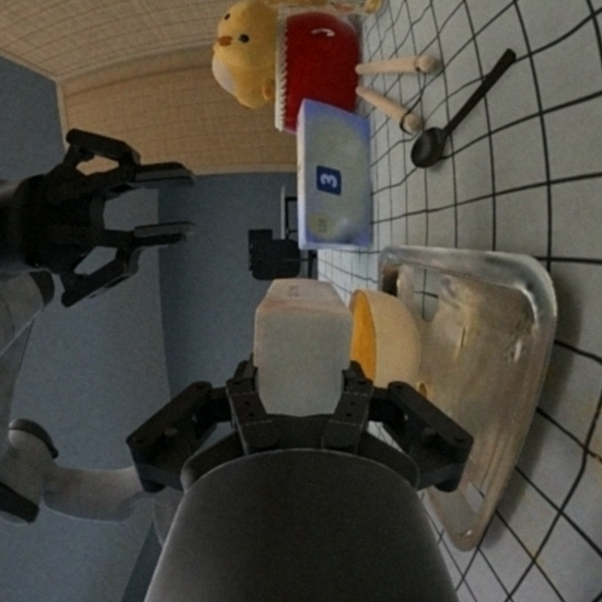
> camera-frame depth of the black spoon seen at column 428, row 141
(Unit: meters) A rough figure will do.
0.24 metres
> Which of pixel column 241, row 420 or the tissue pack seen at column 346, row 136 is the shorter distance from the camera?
Pixel column 241, row 420
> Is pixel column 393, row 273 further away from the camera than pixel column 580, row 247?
Yes
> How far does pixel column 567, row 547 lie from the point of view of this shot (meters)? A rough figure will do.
0.09 metres
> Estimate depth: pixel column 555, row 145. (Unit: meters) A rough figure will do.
0.11 metres
